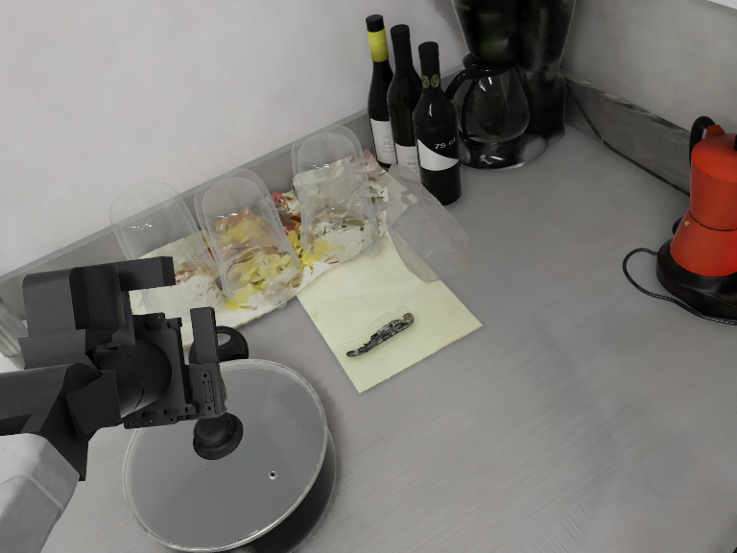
Is the surface at (642, 241) more remote from the camera than the surface at (526, 420)?
1) Yes
2) No
1)
From where this photo was taken, how far away is the glass coffee jug at (502, 108)?
1) 25.8 cm
2) 113.6 cm
3) 238.2 cm
4) 54.2 cm
2)
camera to the clear drinking glass at (220, 205) distance pls
1) 197.7 cm
2) 133.1 cm
3) 89.6 cm
4) 293.7 cm
3)
Depth of the dark wine bottle at (426, 122) from the viewer?
1) 102.2 cm
2) 69.5 cm
1)
Work out which of the yellow paper at (356, 306) and the surface at (447, 517) is closer to the camera.
1) the yellow paper at (356, 306)
2) the surface at (447, 517)
2)
In this picture, how far from the camera is the surface at (606, 242)?
1) 40.8 cm
2) 161.5 cm
3) 102.1 cm
4) 64.5 cm
3)
